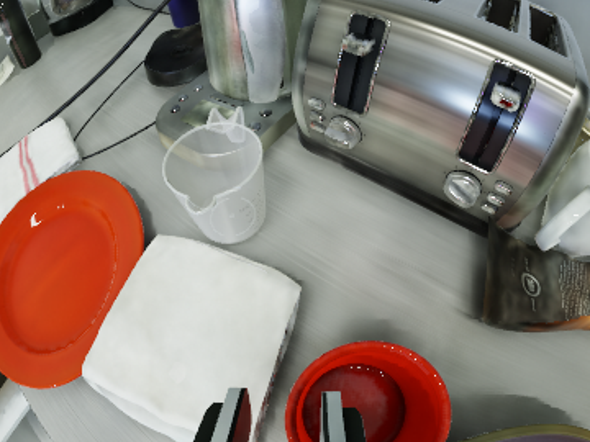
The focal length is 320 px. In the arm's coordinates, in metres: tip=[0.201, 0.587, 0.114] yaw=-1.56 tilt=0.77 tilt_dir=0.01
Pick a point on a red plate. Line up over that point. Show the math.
Red plate: pixel (40, 244)
Spot straight below the gripper: (294, 402)
Gap right in the picture: about -0.315 m
Gap up in the picture: about 0.116 m
Picture right, in the arm's axes = (cos(yaw), sin(yaw)) = (cos(-1.56), sin(-1.56)) = (0.011, -1.000)
Picture up, in the arm's axes = (-sin(yaw), cos(yaw)) = (1.000, 0.011)
Move = gap right * picture right + gap up * picture up = -0.315 * (0.011, -1.000) + 0.116 * (1.000, 0.011) = (0.113, 0.316) m
Target = tip + move = (0.201, 0.587) + (0.113, 0.316) = (0.314, 0.903) m
Distance to move = sqrt(0.113^2 + 0.316^2) = 0.336 m
Lined up to begin with (within 0.02 m)? 0.336 >= 0.02, so no
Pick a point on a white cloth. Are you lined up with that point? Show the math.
White cloth: pixel (208, 320)
Spot straight below the gripper: (294, 402)
Gap right in the picture: about -0.069 m
Gap up in the picture: about 0.057 m
Picture right, in the arm's axes = (cos(yaw), sin(yaw)) = (cos(-1.56), sin(-1.56)) = (0.011, -1.000)
Picture up, in the arm's axes = (-sin(yaw), cos(yaw)) = (1.000, 0.011)
Move = gap right * picture right + gap up * picture up = -0.069 * (0.011, -1.000) + 0.057 * (1.000, 0.011) = (0.056, 0.070) m
Target = tip + move = (0.201, 0.587) + (0.056, 0.070) = (0.257, 0.657) m
Distance to move = sqrt(0.056^2 + 0.070^2) = 0.090 m
Lined up (within 0.02 m)? 0.090 >= 0.02, so no
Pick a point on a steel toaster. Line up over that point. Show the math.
Steel toaster: pixel (420, 105)
Spot straight below the gripper: (294, 402)
Gap right in the picture: about 0.093 m
Gap up in the picture: about 0.195 m
Picture right, in the arm's axes = (cos(yaw), sin(yaw)) = (cos(-1.56), sin(-1.56)) = (0.011, -1.000)
Picture up, in the arm's axes = (-sin(yaw), cos(yaw)) = (1.000, 0.011)
Move = gap right * picture right + gap up * picture up = 0.093 * (0.011, -1.000) + 0.195 * (1.000, 0.011) = (0.196, -0.091) m
Target = tip + move = (0.201, 0.587) + (0.196, -0.091) = (0.397, 0.496) m
Distance to move = sqrt(0.196^2 + (-0.091)^2) = 0.216 m
Lined up to begin with (within 0.02 m)? 0.216 >= 0.02, so no
